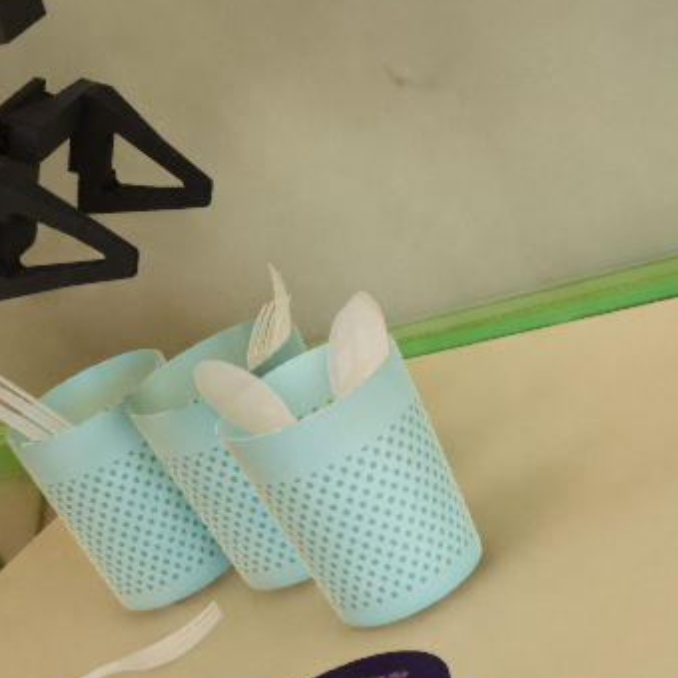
Is the blue cup @ (318, 485) less than 2.1 metres out from the lens? Answer yes or no.
Yes
Is the white spoon @ (252, 403) less than 2 metres out from the lens? Answer yes or no.
Yes
Is the spot at pixel (226, 503) less than 0.8 metres out from the lens? Answer yes or no.
No
Is the spot at pixel (252, 465) less than 3 metres out from the lens? Answer yes or no.
Yes
